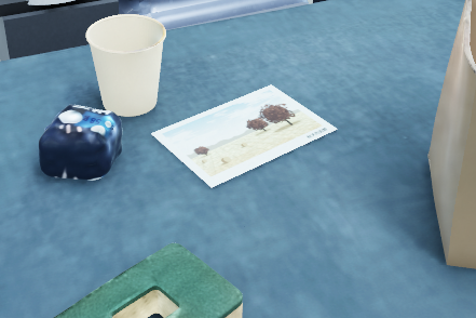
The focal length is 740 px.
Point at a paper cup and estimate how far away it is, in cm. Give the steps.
Pixel: (126, 73)
Opposite edges: (126, 14), (126, 116)
Span in the image = 116 - 14 = 102 px
Physical span: about 9.8 cm
Distance = focal length * physical span / span in the image = 740 * 9.8 / 102 = 71.1 cm
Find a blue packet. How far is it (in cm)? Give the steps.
Pixel: (80, 131)
Opposite edges: (40, 139), (121, 146)
Span in the image = sqrt((121 - 40)^2 + (146 - 139)^2) = 81 px
Physical span: about 7.1 cm
Distance = focal length * physical span / span in the image = 740 * 7.1 / 81 = 64.9 cm
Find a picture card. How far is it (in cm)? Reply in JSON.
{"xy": [266, 116], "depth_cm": 68.9}
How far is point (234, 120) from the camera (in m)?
0.684
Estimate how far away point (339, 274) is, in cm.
52.9
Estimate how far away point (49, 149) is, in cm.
59.9
